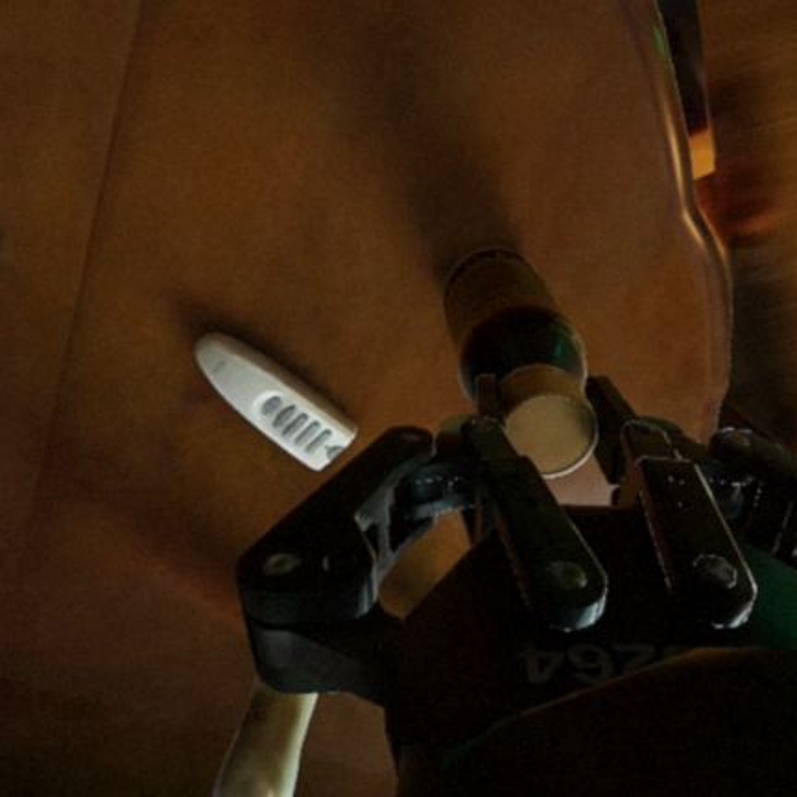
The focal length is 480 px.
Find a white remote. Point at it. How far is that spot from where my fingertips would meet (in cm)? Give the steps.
Where the fingertips would meet: pixel (536, 402), depth ≈ 17.3 cm
White remote: pixel (248, 368), depth ≈ 34.1 cm
Ahead = object depth - fingertip depth = 34.1 - 17.3 = 16.8 cm
Right of the fingertips ≈ -17.9 cm
Down from the fingertips ≈ -2.3 cm
Distance = √(ahead² + right² + down²) = √(16.8² + (-17.9)² + (-2.3)²) = 24.7 cm
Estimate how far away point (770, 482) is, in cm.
11.1
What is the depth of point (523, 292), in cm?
21.4
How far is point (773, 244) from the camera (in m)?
1.08
